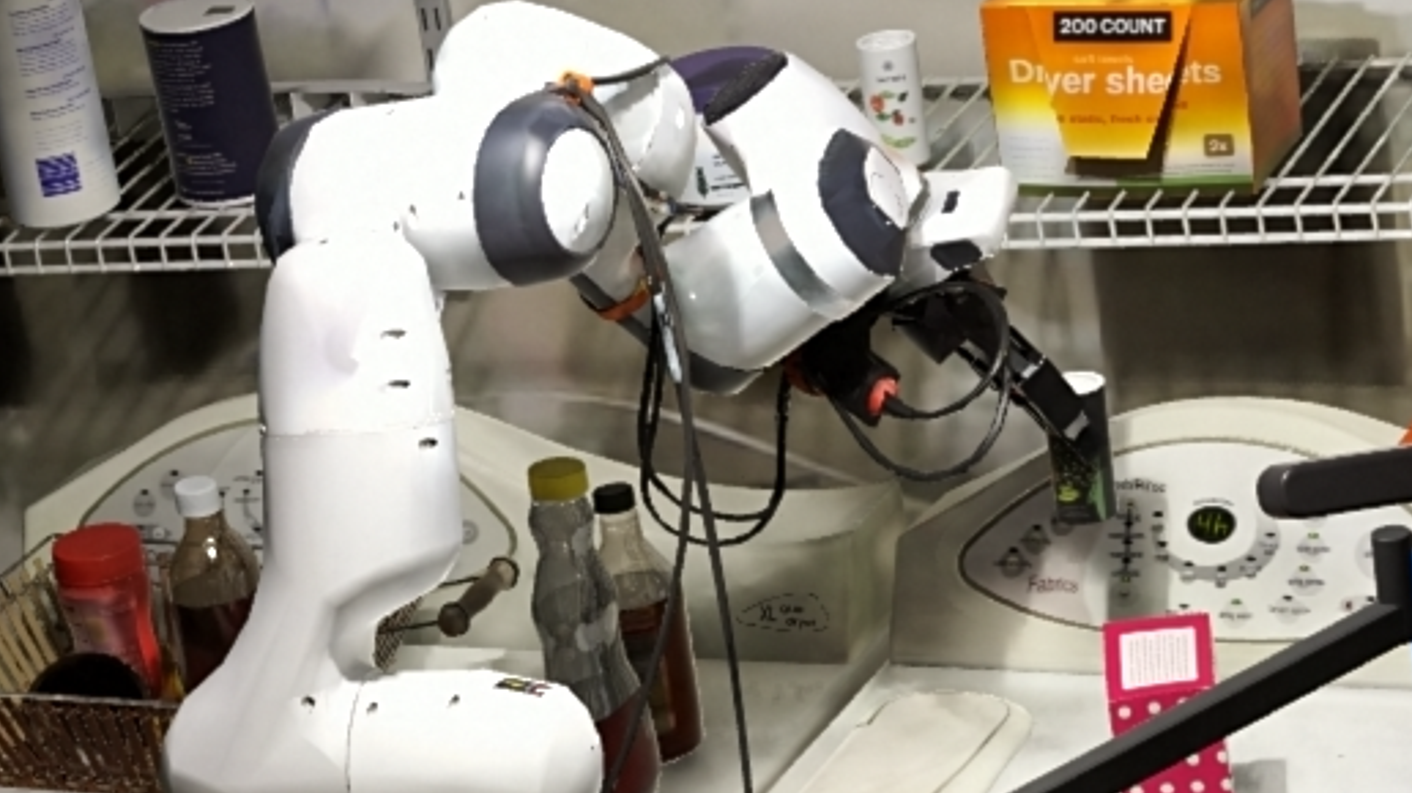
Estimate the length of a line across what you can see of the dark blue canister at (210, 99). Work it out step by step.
True size: about 8.2 cm
Opposite edges: (159, 111), (270, 86)
Size in the image = sqrt((270 - 159)^2 + (111 - 86)^2) = 114 px
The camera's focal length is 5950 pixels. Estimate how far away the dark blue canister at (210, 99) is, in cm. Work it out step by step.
Distance = focal length * true size / size in the image = 5950 * 8.2 / 114 = 428.0 cm
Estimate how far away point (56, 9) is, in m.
4.245
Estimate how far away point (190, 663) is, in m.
4.130
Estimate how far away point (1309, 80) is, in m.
4.185
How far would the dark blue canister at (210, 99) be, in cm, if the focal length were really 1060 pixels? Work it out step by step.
Distance = focal length * true size / size in the image = 1060 * 8.2 / 114 = 76.2 cm
